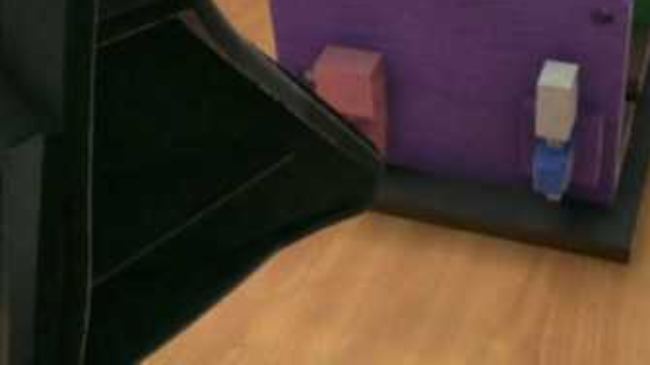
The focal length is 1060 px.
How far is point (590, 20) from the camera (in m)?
0.38
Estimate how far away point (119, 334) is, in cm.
17.1
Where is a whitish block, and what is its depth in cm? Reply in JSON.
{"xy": [555, 117], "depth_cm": 37.8}
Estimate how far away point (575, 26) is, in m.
0.38
